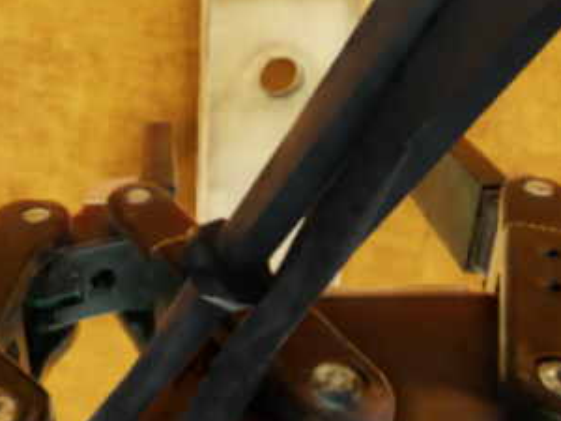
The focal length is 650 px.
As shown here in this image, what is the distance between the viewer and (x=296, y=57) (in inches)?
6.33

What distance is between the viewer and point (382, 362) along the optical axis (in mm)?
90

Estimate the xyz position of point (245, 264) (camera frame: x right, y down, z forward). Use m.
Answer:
(-0.003, 0.005, 0.057)

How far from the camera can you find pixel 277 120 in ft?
0.558

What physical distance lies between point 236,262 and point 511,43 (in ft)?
0.096

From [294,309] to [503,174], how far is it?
9.7cm

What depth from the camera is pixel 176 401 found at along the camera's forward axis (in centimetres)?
8.0

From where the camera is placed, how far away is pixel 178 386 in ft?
0.271

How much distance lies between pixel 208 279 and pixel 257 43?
4.48 inches

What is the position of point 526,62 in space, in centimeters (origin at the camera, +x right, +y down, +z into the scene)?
(1.2, -0.8, 3.6)

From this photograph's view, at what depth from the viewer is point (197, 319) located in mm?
61

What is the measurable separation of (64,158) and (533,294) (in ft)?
0.387

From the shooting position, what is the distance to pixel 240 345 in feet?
0.205

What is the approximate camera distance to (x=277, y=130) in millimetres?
171

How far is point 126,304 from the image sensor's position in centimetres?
12.2

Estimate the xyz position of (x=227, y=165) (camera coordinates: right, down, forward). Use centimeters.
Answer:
(-1.5, -1.2, 17.3)
